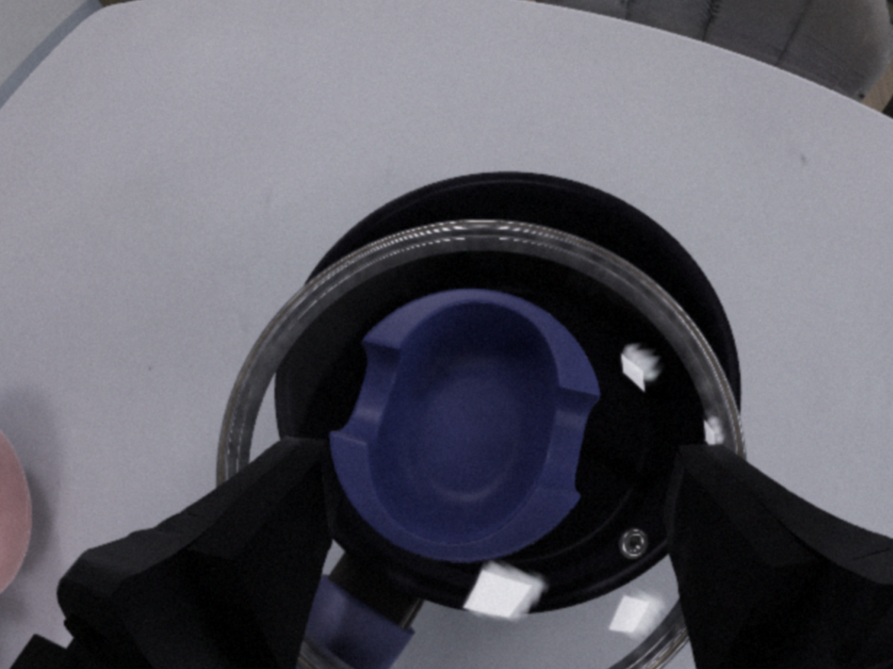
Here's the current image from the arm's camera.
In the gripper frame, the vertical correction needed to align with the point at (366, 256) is 4 centimeters up.
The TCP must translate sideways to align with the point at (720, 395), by 7 centimeters right.
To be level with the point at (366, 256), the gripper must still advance 7 centimeters.
